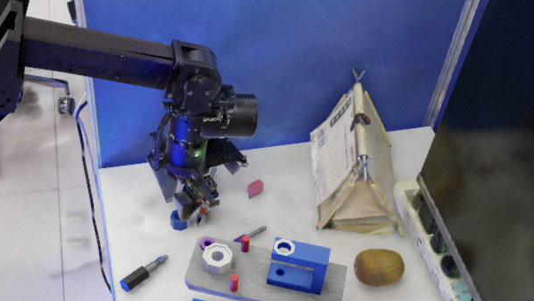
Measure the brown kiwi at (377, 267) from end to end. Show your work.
Physical size ~ 7.2 cm
Edge pixels: (353, 267), (404, 267)
Size in the image = 404 - 353 = 51 px
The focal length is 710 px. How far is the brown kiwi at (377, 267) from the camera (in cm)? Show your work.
Distance = focal length * physical size / size in the image = 710 * 7.2 / 51 = 100.2 cm
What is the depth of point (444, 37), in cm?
113.4
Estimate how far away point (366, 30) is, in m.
1.095
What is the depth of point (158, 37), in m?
1.034
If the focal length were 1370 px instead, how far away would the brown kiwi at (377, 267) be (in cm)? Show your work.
Distance = focal length * physical size / size in the image = 1370 * 7.2 / 51 = 193.4 cm
